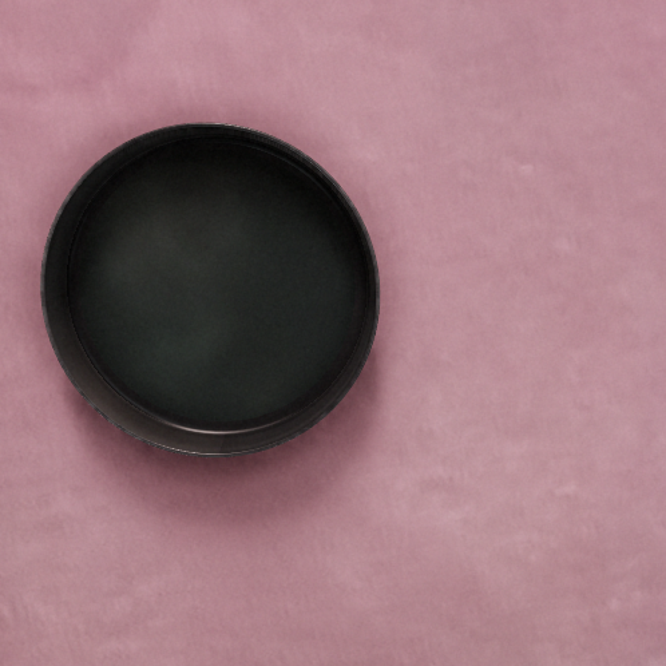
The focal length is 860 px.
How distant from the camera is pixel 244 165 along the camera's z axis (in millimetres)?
211

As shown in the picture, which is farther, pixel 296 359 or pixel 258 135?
pixel 296 359

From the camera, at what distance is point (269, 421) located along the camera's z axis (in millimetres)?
225

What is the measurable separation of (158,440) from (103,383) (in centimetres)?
2.2

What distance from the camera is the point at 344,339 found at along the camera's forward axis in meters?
0.22

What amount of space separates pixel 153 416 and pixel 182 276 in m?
0.04

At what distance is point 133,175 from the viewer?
0.697 ft

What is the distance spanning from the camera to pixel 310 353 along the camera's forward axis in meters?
0.22

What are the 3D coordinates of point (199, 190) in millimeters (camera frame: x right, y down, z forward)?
(-33, -36, 213)

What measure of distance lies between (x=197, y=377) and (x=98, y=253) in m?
0.04

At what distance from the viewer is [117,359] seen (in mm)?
222

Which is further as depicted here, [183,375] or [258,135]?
[183,375]

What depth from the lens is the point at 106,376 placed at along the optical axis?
22.3 cm

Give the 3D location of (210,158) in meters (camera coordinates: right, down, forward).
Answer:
(-0.030, -0.043, 0.211)

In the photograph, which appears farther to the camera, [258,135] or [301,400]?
[301,400]

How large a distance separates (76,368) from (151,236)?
0.04m

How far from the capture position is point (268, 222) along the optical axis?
8.42 inches

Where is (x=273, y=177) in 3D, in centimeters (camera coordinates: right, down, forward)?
(-1.5, -3.9, 21.2)

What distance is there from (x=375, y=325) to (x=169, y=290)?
0.176 ft

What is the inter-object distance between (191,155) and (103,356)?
0.06 m

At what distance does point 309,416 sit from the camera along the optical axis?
217 millimetres
